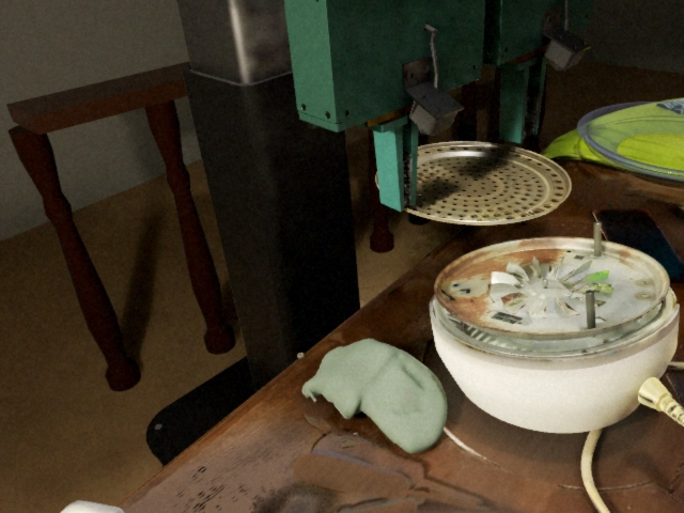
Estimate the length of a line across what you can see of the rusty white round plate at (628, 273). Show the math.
Real span ≈ 18.0 cm
Edges: (448, 312), (661, 265)
Apparent span = √((661 − 448)² + (312 − 265)²) = 218 px
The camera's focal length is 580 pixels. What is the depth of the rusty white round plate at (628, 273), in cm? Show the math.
Distance = focal length × real span ÷ apparent span = 580 × 18.0 ÷ 218 = 47.9 cm
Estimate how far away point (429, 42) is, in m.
0.41
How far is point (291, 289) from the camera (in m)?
0.74
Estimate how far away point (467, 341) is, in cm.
45.4
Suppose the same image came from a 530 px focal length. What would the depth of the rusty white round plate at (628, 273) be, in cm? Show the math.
Distance = focal length × real span ÷ apparent span = 530 × 18.0 ÷ 218 = 43.8 cm
